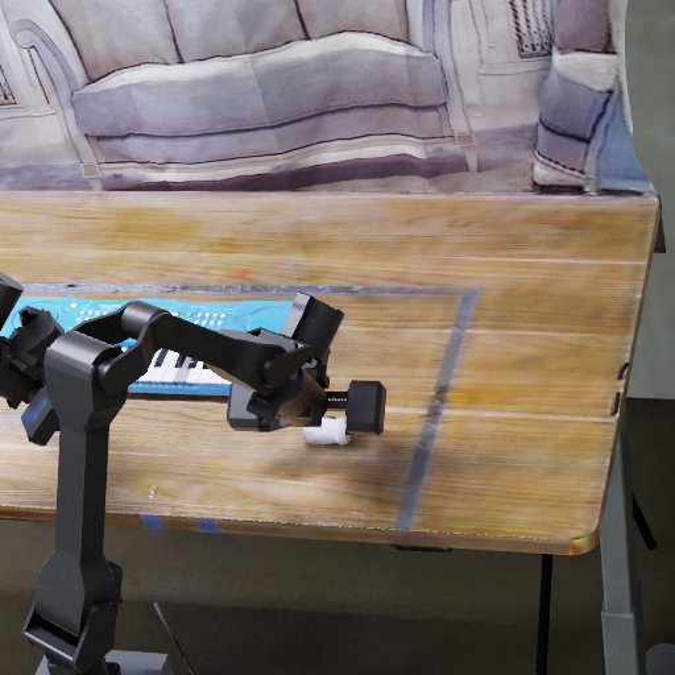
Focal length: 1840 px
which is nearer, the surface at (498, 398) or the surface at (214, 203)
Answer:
surface at (498, 398)
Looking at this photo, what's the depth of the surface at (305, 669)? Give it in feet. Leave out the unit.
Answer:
10.4
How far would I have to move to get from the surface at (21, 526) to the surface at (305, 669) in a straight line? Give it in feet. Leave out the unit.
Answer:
2.4
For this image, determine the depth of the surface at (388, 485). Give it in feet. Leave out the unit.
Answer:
7.1
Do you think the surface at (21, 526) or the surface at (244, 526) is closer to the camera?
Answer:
surface at (244, 526)
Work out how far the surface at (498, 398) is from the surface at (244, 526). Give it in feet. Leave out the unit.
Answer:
1.2
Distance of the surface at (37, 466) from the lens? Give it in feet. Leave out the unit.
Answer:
7.6
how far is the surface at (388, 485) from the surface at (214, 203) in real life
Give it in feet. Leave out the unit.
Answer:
2.5
